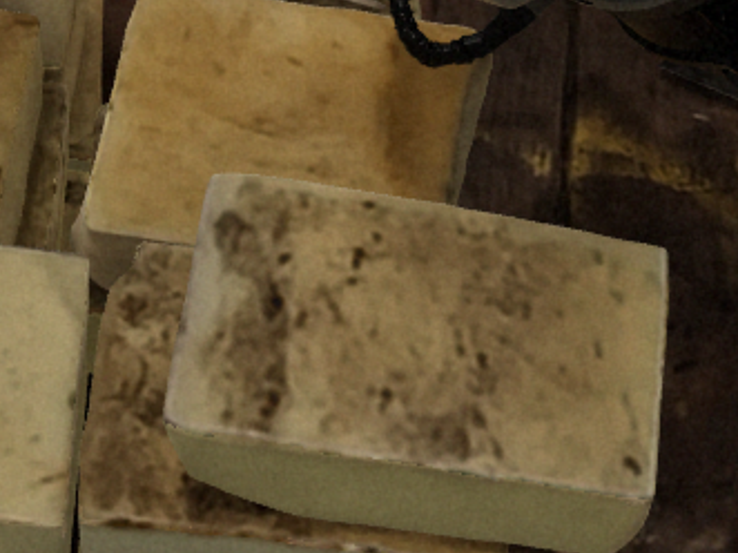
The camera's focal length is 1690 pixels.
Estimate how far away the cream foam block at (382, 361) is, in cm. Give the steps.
Physical size ≈ 14.6 cm
Opposite edges: (178, 328), (659, 406)
Size in pixels = √((659 − 178)² + (406 − 328)²) = 487 px
Depth = focal length × physical size ÷ size in pixels = 1690 × 14.6 ÷ 487 = 50.7 cm
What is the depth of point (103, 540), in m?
0.53
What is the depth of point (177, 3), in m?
0.60
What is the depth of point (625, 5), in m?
0.52
